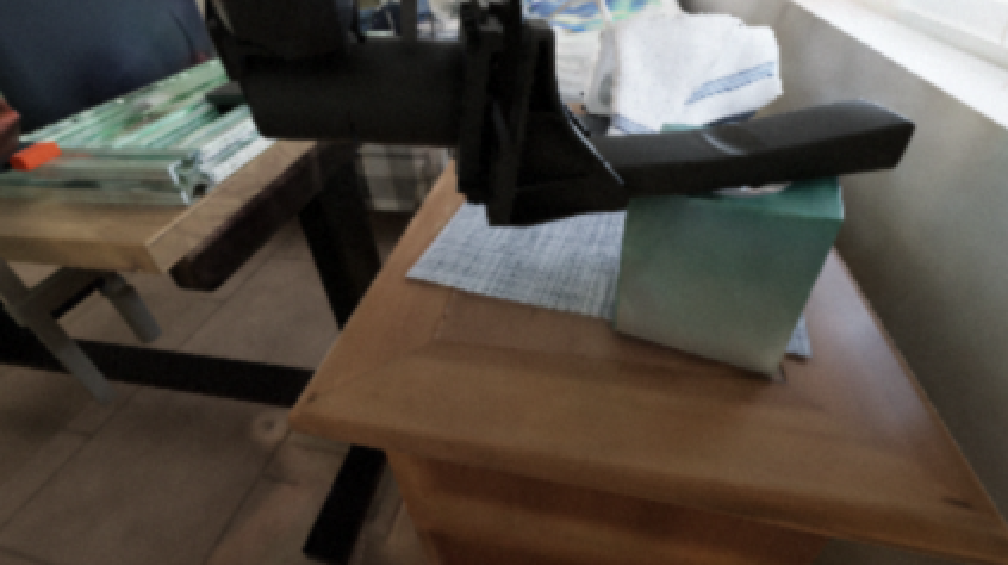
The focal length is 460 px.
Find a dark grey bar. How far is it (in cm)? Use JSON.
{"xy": [675, 172], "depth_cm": 26.5}
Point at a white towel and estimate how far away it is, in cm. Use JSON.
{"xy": [716, 84], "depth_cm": 62.5}
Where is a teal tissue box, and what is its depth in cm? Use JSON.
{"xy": [758, 272], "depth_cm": 28.0}
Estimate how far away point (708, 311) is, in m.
0.31
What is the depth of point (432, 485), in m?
0.42
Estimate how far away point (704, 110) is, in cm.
63.7
